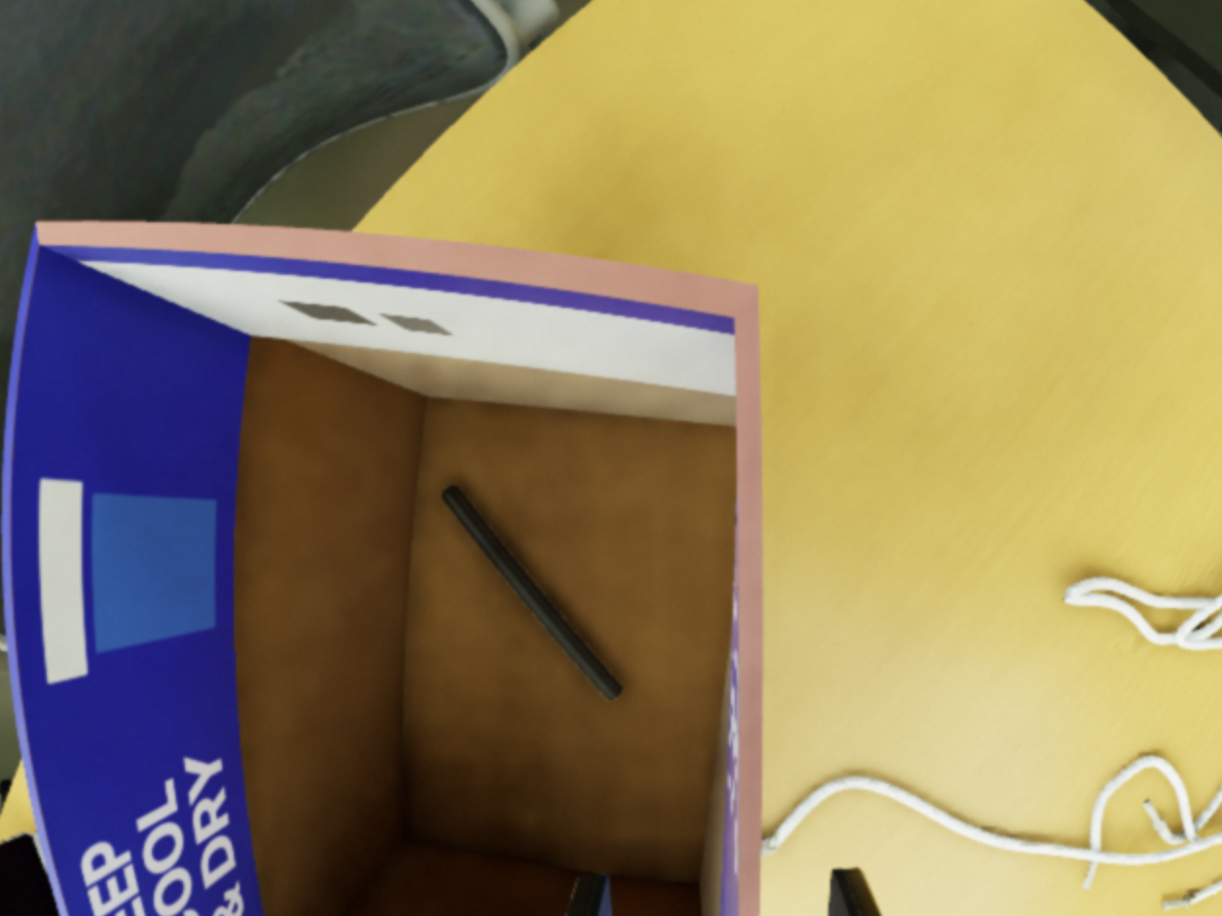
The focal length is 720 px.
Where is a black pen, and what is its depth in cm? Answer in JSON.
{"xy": [577, 646], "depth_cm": 31.5}
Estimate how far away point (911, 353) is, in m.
0.333
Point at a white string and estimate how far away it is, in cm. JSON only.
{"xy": [1051, 848], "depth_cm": 32.3}
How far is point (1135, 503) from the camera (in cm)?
33.5
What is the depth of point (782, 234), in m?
0.333
